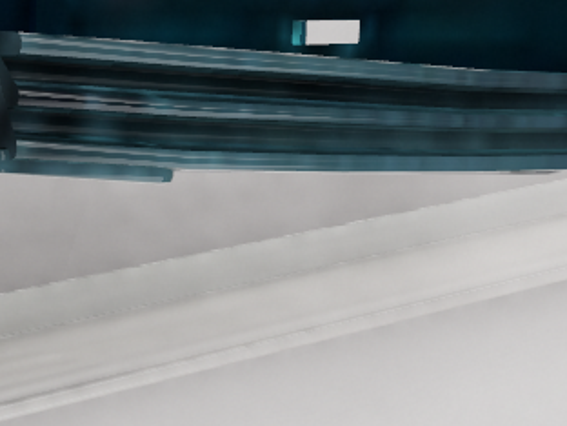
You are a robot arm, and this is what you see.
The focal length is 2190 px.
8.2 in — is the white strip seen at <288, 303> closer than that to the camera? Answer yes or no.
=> No
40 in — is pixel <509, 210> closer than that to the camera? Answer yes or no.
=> Yes
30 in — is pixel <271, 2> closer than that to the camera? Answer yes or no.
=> Yes
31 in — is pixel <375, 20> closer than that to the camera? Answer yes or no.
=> Yes
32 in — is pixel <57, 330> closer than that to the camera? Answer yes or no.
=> Yes
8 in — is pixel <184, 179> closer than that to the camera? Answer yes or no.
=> No
